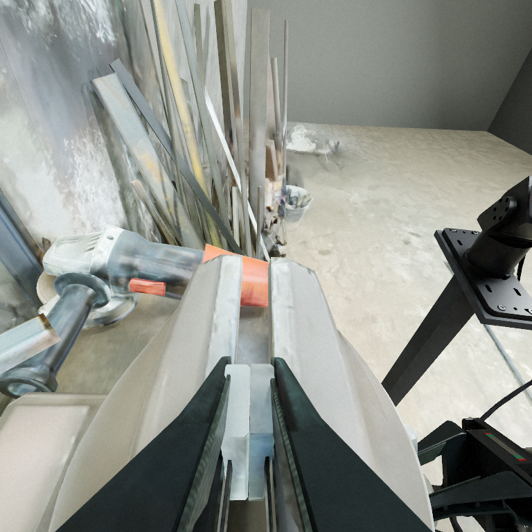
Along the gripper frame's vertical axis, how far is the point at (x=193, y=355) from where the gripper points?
Down: 2.1 cm
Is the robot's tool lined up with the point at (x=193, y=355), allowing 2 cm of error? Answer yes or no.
No
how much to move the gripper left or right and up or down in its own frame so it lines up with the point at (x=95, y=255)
Left: 16.5 cm, down: 4.6 cm
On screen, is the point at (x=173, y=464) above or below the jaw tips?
Below
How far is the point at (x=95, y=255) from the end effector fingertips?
27.3 cm
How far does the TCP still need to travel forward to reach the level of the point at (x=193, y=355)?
3.3 cm
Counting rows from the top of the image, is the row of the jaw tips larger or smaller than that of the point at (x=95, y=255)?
Larger
